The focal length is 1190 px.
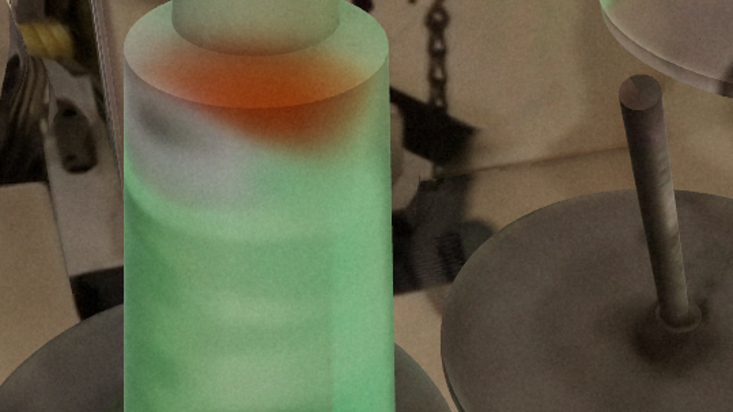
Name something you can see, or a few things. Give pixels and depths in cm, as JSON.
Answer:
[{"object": "light green thread cone", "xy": [264, 238], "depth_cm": 16.9}]

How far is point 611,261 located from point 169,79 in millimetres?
177

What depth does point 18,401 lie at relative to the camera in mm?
269

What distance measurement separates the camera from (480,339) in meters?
0.29

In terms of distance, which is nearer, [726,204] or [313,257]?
[313,257]

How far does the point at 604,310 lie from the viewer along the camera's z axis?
29.9 centimetres

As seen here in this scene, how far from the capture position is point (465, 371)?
0.28 m

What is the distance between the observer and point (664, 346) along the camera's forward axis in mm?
290

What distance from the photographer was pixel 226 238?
0.17 m

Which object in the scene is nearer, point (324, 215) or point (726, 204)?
point (324, 215)

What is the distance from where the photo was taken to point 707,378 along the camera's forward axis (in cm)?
28.2

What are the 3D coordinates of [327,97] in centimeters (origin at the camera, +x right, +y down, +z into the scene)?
(-0.5, -1.5, 16.1)

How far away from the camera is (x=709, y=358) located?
0.940ft

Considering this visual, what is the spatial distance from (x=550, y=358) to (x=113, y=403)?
103 millimetres

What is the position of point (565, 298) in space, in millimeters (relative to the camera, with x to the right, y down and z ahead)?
(49, 23, 302)

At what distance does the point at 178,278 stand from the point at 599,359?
5.56 inches

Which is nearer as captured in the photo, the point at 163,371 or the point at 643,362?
the point at 163,371

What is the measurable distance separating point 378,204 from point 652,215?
0.07 meters
